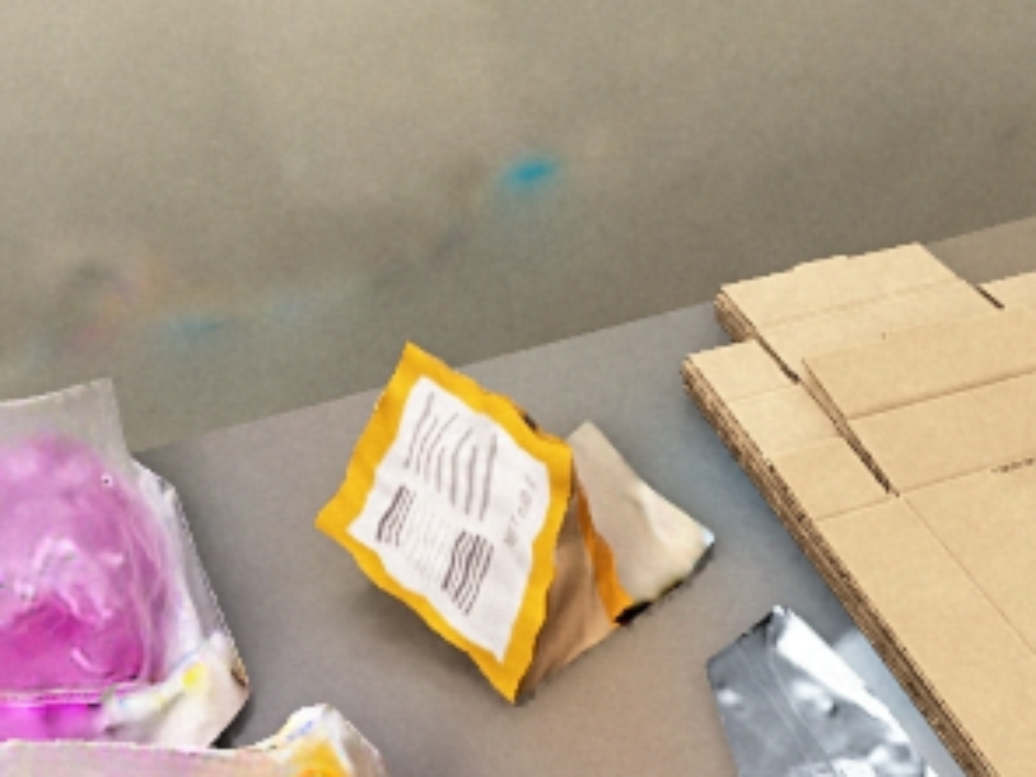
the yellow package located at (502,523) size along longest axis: 12.1 centimeters
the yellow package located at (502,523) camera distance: 40.4 centimeters
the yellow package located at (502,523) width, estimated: 8.1 centimeters
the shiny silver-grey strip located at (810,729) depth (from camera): 38.2 centimeters
